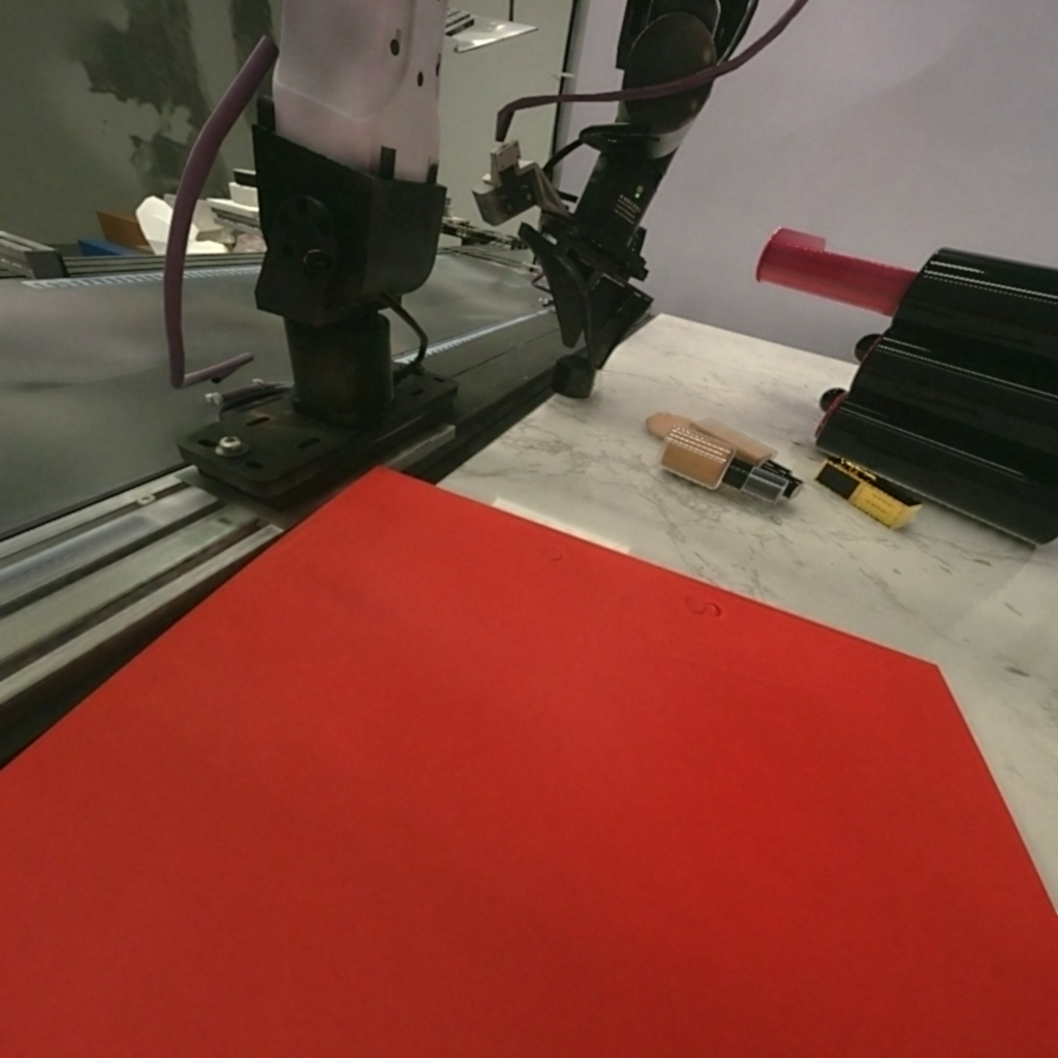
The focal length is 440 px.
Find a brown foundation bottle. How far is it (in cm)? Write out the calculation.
Position in the image: (690, 449)
Edge pixels: (662, 441), (747, 478)
Span in the image = √((747 - 662)² + (478 - 441)²) = 93 px
Physical span ≈ 7.0 cm
Depth = focal length × physical span / span in the image = 440 × 7.0 / 93 = 33.1 cm
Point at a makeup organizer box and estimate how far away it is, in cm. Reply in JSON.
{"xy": [974, 417], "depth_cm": 36.4}
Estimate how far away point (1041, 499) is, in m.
0.35
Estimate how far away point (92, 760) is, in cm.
13.6
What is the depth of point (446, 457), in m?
0.35
